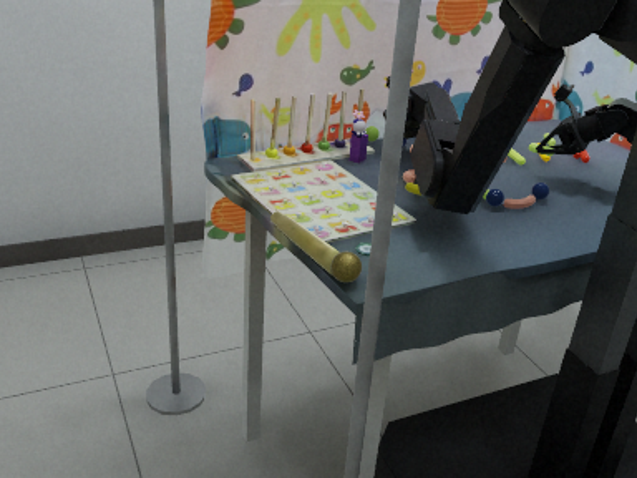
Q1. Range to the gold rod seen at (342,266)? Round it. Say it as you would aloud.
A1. One hundred two centimetres.

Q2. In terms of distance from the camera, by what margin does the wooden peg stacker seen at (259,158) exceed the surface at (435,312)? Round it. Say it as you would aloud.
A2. Thirty-six centimetres.

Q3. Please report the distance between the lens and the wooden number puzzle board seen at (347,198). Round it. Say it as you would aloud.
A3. One hundred thirty centimetres.

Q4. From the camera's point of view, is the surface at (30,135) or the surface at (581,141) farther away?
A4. The surface at (30,135).

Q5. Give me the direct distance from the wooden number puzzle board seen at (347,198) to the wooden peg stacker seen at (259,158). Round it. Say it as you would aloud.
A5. Twenty-four centimetres.

